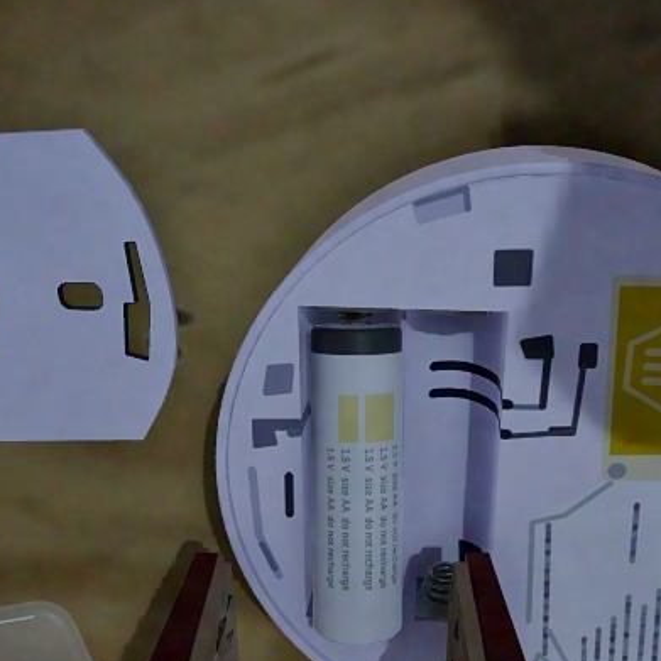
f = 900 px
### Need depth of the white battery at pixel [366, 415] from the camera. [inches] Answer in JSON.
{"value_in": 5}

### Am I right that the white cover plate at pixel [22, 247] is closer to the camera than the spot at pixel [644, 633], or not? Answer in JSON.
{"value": false}

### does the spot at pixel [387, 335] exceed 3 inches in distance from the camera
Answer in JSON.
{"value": true}

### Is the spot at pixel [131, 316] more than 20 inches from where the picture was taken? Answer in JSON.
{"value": false}

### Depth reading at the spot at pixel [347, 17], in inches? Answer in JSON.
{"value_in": 6}

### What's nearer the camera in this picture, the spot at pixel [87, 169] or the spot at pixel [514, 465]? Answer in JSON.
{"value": "spot at pixel [514, 465]"}

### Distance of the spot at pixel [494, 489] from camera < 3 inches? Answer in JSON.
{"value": false}

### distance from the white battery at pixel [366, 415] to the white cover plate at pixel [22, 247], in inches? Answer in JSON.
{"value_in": 3}

